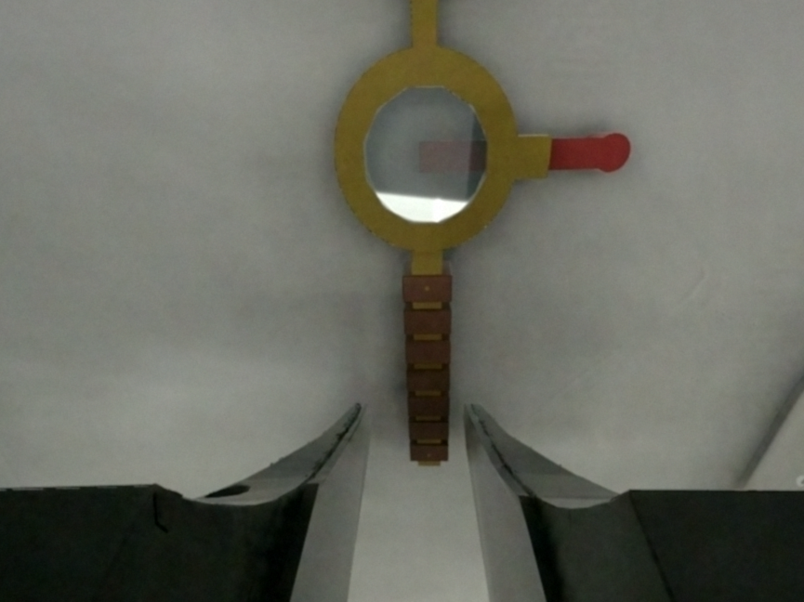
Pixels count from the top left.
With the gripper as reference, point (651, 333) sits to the right.
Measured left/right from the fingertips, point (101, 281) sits 0.096 meters to the left.
